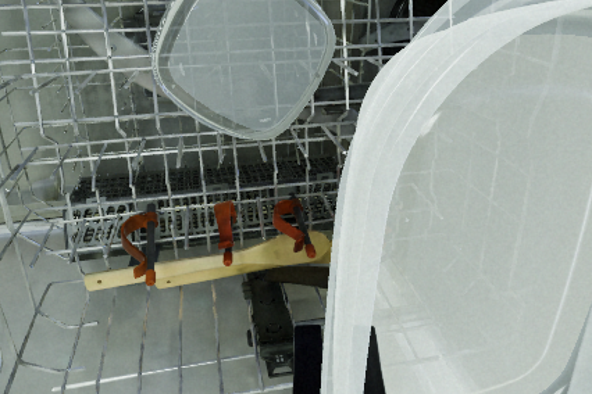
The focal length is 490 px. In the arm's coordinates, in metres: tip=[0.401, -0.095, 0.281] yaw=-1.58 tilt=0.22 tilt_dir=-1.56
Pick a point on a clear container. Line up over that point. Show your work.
Clear container: pixel (246, 88)
Spot straight below the gripper: (234, 84)
Gap right in the image ≈ 0.011 m
Gap up in the image ≈ -0.003 m
Image right, in the arm's axes = (cos(yaw), sin(yaw)) = (cos(-1.58), sin(-1.58)) = (-0.009, -1.000)
Image up, in the arm's axes = (-sin(yaw), cos(yaw)) = (1.000, -0.009)
Move = gap right × image right + gap up × image up = 0.011 × (-0.009, -1.000) + (-0.003) × (1.000, -0.009) = (-0.003, -0.011) m
Goal = tip + move = (0.401, -0.095) + (-0.003, -0.011) = (0.398, -0.106) m
Length of the move = √((-0.003)² + (-0.011)²) = 0.011 m
Lined up to begin with (within 0.02 m)? 0.011 < 0.02, so yes
